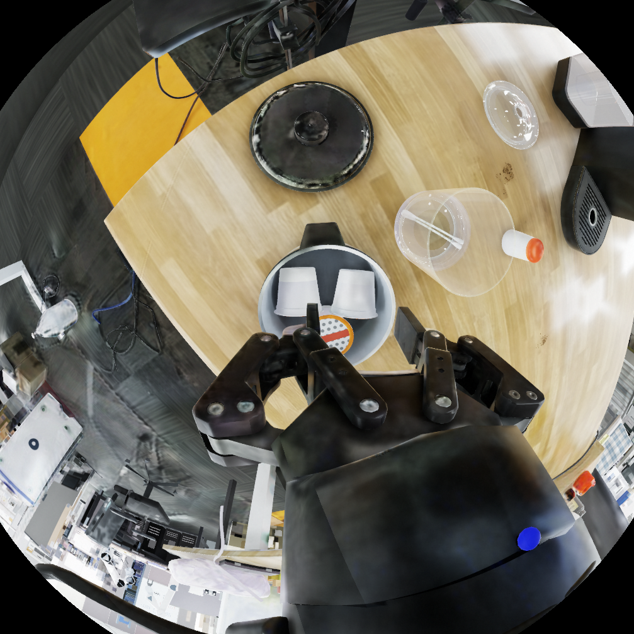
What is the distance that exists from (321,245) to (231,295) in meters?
0.13

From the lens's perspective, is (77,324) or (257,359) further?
(77,324)

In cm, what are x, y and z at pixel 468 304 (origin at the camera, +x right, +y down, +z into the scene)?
(19.5, -1.6, 29.5)

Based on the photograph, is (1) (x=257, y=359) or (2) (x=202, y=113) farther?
(2) (x=202, y=113)

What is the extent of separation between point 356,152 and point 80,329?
5.793 ft

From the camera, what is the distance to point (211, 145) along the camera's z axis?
0.21 meters

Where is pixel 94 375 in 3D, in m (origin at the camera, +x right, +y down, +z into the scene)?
(-1.514, 0.399, 1.274)

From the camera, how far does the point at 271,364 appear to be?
0.398 feet

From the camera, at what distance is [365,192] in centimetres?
24.1

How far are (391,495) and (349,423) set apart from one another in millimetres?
42

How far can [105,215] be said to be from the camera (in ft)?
2.86

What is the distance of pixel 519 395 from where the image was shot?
0.08 meters

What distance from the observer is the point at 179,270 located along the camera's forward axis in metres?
0.27

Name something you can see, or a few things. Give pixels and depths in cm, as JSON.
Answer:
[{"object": "clear container", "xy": [497, 239], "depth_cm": 19.1}, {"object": "clear disc", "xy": [514, 124], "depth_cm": 18.0}, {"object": "coffee pod", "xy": [362, 303], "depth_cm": 24.3}, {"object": "black pot lid", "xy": [303, 153], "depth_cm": 20.9}, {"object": "drip tray", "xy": [587, 233], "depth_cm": 21.6}]

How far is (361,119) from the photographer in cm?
19.5

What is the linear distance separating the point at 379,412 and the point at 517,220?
12.99 inches

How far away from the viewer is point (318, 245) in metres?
0.21

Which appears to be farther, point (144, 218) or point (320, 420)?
point (144, 218)
